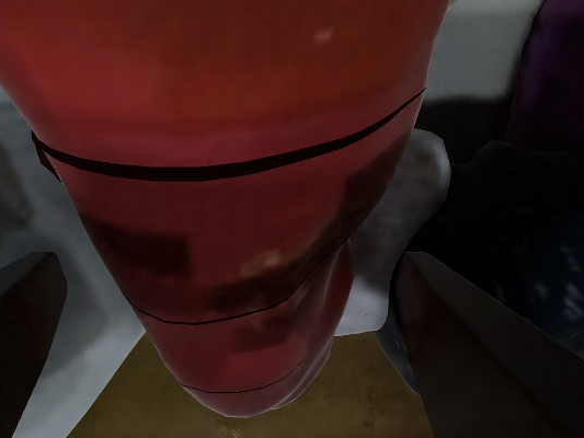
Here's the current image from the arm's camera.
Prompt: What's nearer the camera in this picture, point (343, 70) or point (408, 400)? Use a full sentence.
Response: Of the two, point (343, 70) and point (408, 400), the one nearest the camera is point (343, 70).

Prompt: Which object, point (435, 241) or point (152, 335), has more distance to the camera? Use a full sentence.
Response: When point (435, 241) and point (152, 335) are compared by camera distance, the farther is point (435, 241).

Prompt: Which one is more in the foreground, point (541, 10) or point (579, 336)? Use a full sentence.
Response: Weighing point (541, 10) against point (579, 336) for camera distance, the nearer is point (579, 336).

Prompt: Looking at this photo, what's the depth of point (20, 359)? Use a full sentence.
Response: From the lens, point (20, 359) is about 3.0 inches away.

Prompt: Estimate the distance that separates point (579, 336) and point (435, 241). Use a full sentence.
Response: Measured in 3D, the distance from point (579, 336) to point (435, 241) is 1.6 inches.

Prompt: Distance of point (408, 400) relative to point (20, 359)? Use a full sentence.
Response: As the crow flies, point (20, 359) to point (408, 400) is 5.9 inches.

